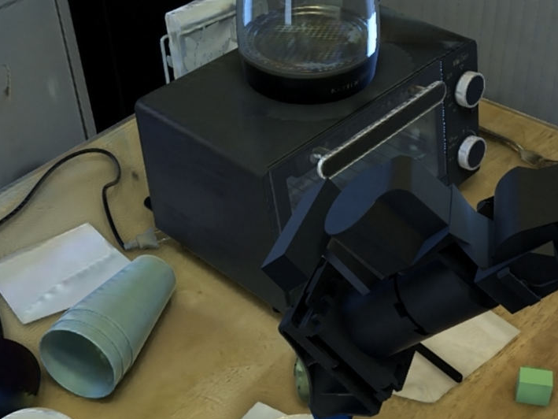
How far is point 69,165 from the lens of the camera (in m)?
1.226

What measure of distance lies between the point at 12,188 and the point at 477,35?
1.655 meters

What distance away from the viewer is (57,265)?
1056 mm

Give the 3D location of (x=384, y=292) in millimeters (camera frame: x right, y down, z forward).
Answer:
(73, 57, 600)

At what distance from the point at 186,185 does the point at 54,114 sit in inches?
57.37

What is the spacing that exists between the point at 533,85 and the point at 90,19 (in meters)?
1.216

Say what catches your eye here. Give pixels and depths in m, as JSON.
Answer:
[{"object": "cup", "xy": [137, 313], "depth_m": 0.910}]

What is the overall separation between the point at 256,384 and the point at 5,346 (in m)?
0.278

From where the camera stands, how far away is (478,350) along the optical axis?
92.8 cm

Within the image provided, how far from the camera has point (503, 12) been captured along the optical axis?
7.816 ft

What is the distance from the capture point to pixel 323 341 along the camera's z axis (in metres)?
0.630

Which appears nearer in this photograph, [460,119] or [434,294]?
[434,294]

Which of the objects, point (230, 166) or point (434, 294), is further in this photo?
point (230, 166)

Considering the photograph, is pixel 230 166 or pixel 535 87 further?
pixel 535 87

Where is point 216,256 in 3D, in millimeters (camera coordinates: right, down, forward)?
(-71, 53, 998)

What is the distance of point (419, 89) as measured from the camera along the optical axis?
95.7cm

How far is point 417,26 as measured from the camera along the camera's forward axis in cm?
106.5

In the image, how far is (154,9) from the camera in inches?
91.52
